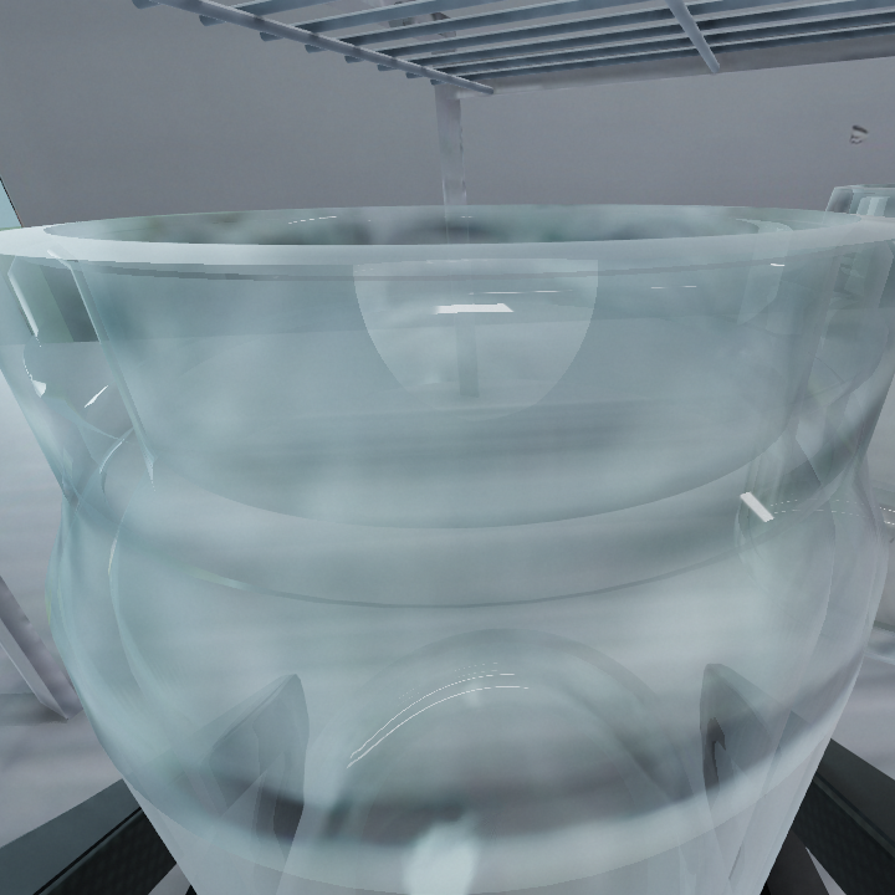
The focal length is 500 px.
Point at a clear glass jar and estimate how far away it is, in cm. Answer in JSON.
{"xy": [362, 542], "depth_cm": 2.0}
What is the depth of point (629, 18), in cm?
13.0
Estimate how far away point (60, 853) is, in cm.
4.8
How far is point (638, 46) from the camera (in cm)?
15.9
